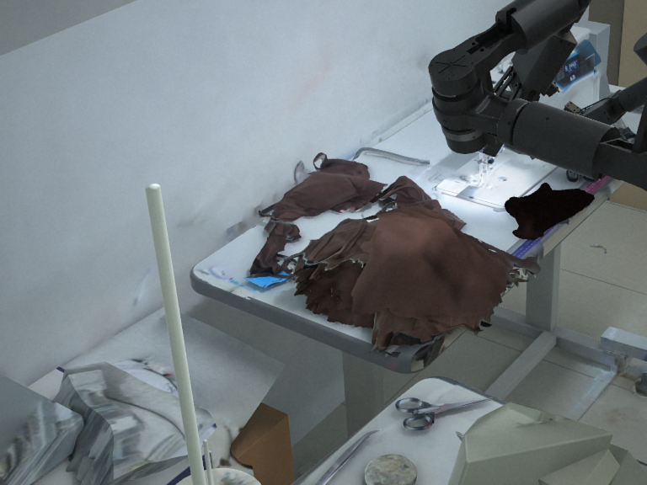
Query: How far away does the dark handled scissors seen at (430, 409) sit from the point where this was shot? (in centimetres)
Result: approximately 175 cm
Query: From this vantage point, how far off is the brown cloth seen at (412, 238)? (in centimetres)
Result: approximately 197 cm
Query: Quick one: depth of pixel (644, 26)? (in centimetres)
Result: approximately 347 cm
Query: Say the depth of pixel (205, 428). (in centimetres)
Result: approximately 184 cm
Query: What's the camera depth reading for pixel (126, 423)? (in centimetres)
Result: approximately 180 cm
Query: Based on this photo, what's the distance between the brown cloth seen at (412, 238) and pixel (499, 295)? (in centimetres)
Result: approximately 20 cm
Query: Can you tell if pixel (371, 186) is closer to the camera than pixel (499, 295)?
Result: no
